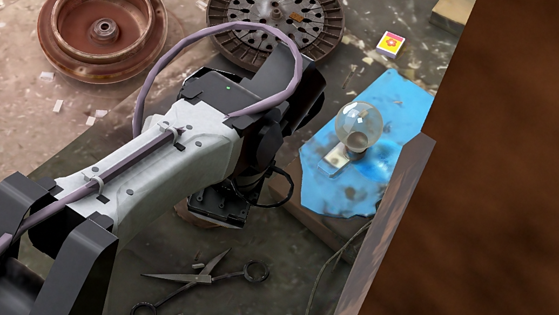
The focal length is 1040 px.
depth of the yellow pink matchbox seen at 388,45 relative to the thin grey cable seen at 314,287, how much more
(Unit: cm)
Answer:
26 centimetres
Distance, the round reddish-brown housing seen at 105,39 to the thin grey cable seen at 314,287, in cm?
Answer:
51 centimetres
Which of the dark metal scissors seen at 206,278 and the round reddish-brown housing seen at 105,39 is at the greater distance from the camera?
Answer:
the round reddish-brown housing
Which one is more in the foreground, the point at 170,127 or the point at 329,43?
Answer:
the point at 170,127
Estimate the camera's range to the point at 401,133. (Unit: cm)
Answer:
128 centimetres
